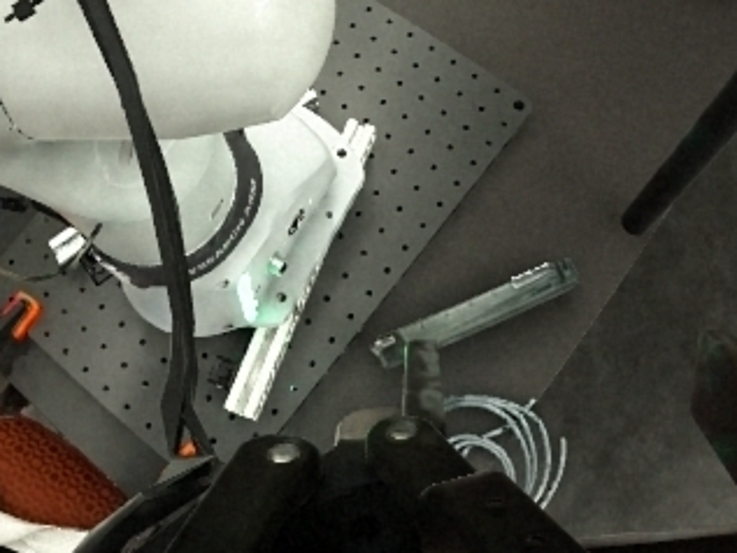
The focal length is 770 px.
I want to know how far the coiled cord at (475, 400) is from the grey-green bar at (545, 289). Report lengths in m. Roughly is fine. Digits only.

0.11

I want to know how far the point at (714, 352) is from the point at (610, 456). Report lengths in m. Roughly is fine. Digits only.

1.29

I want to know how far the point at (145, 498) is from the point at (628, 231). Report lengths in m. Roughly is fine. Digits only.

0.63

